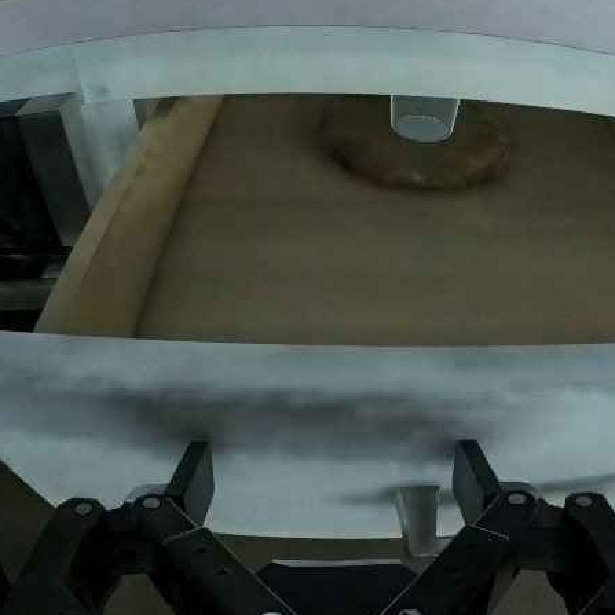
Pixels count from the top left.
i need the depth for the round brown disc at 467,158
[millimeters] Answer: 394 millimetres, roughly.
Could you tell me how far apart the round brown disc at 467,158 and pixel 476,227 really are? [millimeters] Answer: roughly 74 millimetres
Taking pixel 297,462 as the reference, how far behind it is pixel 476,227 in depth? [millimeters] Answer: Close to 174 millimetres.
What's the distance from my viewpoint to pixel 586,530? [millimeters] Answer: Close to 107 millimetres.
